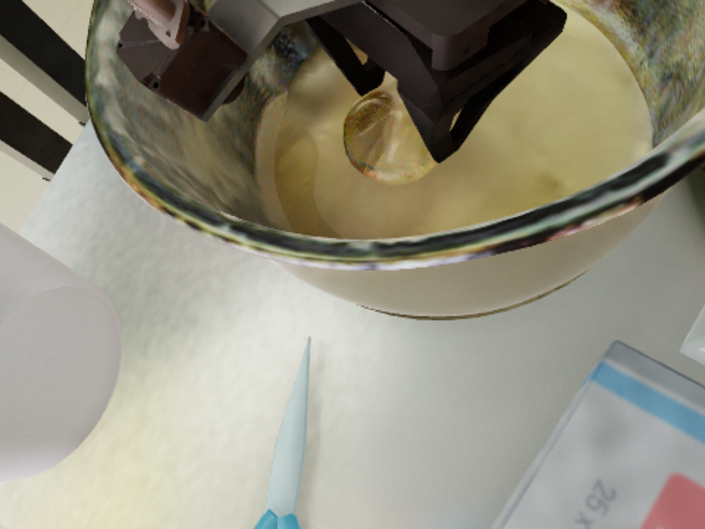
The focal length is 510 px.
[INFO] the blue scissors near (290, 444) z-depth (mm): 227
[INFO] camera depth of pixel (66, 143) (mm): 651
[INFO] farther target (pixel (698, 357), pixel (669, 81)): pixel (669, 81)
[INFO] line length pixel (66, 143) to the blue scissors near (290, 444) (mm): 587
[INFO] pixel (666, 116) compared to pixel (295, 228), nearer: pixel (666, 116)
